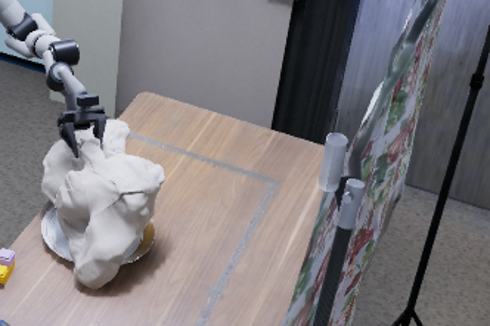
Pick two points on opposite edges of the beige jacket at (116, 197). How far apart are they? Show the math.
Physical span ≈ 26.0 cm
Opposite edges: (57, 221), (165, 179)
Span in pixels = √((165 - 57)² + (221 - 179)²) = 116 px
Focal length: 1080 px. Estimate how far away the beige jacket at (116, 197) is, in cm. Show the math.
Depth = focal length × physical span / span in pixels = 1080 × 26.0 / 116 = 242.1 cm
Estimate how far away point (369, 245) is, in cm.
196.5
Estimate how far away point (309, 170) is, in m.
2.76
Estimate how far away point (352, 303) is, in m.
2.11
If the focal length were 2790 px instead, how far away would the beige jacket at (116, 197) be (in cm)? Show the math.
Depth = focal length × physical span / span in pixels = 2790 × 26.0 / 116 = 625.3 cm
